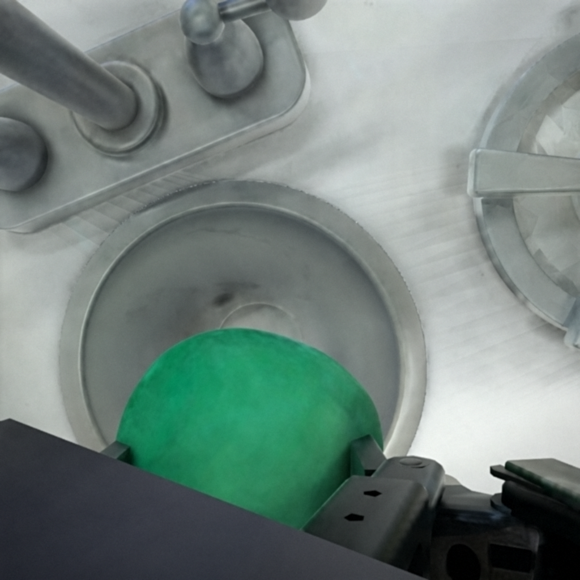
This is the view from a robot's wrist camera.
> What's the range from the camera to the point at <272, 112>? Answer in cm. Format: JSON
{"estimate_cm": 24.2}
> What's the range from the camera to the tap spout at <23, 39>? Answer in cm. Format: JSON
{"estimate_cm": 15.6}
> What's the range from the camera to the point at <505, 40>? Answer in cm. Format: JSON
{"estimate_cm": 24.7}
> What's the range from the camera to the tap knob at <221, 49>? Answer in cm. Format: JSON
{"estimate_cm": 20.9}
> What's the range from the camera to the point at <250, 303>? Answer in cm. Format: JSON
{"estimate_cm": 32.6}
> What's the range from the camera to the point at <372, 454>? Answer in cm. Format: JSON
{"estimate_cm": 12.5}
